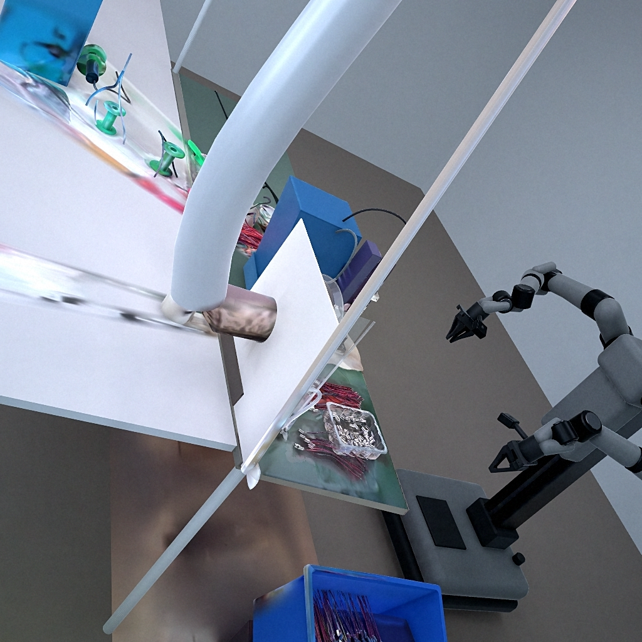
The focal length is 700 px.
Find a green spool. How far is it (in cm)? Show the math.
Location: (110, 129)
Opposite edges: (103, 132), (116, 103)
Apparent size = √((116 - 103)² + (132 - 103)²) = 32 px
Real size ≈ 9.1 cm
Distance from the camera = focal length · real size / apparent size = 700 · 9.1 / 32 = 199.1 cm
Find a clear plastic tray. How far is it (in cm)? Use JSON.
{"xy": [333, 423], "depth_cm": 152.4}
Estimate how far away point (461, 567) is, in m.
2.357
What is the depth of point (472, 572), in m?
2.370
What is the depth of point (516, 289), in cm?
209.5
